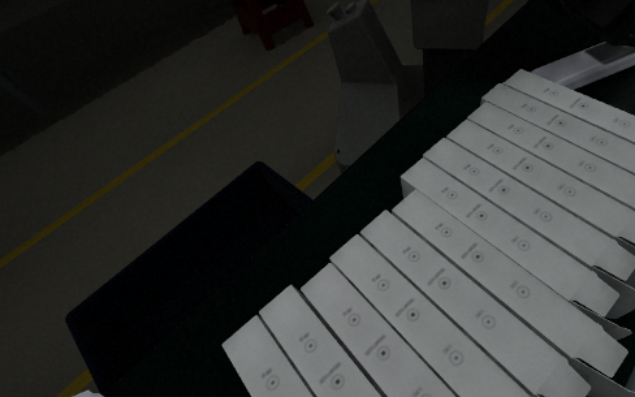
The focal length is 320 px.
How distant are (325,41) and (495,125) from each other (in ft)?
6.389

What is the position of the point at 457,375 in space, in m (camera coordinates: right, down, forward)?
(0.087, 0.108, 0.180)

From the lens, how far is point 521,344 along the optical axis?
6.93 inches

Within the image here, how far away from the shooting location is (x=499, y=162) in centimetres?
25.3

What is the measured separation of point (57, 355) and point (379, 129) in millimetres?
1326

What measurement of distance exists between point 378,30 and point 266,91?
1130 millimetres

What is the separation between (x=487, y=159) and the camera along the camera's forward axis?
10.18 inches

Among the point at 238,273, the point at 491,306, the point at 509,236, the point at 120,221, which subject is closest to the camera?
the point at 491,306

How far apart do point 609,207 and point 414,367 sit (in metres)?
0.187

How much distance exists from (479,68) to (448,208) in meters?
0.281

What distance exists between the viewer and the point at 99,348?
60.9 cm

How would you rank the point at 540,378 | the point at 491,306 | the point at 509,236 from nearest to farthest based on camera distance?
1. the point at 540,378
2. the point at 491,306
3. the point at 509,236

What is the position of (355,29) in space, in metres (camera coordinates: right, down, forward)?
(0.107, -0.412, 0.800)

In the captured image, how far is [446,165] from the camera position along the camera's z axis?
26.8cm

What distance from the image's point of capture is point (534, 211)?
0.219 metres

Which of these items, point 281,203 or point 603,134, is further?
point 281,203

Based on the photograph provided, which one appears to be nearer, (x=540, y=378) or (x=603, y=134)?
(x=540, y=378)

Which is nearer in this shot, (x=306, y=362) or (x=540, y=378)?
(x=540, y=378)

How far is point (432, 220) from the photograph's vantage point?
24.4 centimetres

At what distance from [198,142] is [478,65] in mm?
1566

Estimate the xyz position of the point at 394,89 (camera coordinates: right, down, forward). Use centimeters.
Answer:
(22.7, -30.4, 88.1)

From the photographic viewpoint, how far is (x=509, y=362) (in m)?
0.173

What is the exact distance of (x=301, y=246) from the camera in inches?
13.49
